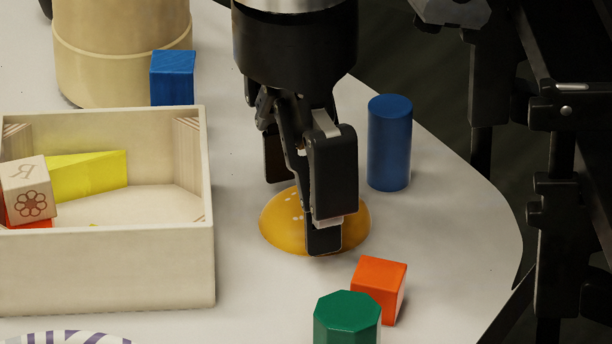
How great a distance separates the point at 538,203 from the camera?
3.975ft

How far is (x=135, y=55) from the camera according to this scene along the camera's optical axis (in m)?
1.44

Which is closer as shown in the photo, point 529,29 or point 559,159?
point 559,159

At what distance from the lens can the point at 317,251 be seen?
1.32 m

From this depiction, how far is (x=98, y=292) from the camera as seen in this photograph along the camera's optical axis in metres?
1.28

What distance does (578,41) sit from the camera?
1285mm

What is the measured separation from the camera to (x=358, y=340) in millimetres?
1221

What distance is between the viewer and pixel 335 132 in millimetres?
1251

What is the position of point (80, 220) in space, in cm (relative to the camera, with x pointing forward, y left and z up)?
(136.3, 14.2, -3.1)

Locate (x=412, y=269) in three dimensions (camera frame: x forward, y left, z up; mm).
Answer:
(1329, -66, -60)

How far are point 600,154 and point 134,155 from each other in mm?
334

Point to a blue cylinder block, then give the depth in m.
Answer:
(382, 165), 1.383 m

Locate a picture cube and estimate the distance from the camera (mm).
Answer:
[39, 197], 1280 mm

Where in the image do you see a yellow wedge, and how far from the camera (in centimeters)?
[69,169], 136.6 centimeters

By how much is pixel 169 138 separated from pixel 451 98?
4.948ft

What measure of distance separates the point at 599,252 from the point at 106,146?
1301 mm

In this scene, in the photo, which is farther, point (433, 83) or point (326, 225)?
point (433, 83)

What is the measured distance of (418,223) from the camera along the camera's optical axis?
1368 millimetres

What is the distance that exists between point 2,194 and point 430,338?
0.28 metres
